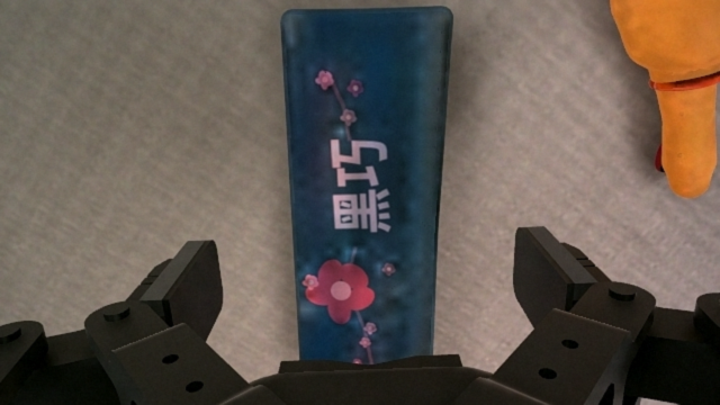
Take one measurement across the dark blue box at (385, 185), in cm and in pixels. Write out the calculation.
Real size ~ 5.4 cm
Edge pixels: (289, 187), (441, 184)
Apparent size = sqrt((441 - 289)**2 + (187 - 184)**2) = 152 px
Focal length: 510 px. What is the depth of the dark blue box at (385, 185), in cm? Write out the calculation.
Depth = focal length * real size / apparent size = 510 * 5.4 / 152 = 18.1 cm
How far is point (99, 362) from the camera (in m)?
0.099
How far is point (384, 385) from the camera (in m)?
0.081
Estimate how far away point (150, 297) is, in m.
0.112
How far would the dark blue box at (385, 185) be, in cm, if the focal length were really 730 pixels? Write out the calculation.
Depth = focal length * real size / apparent size = 730 * 5.4 / 152 = 25.9 cm
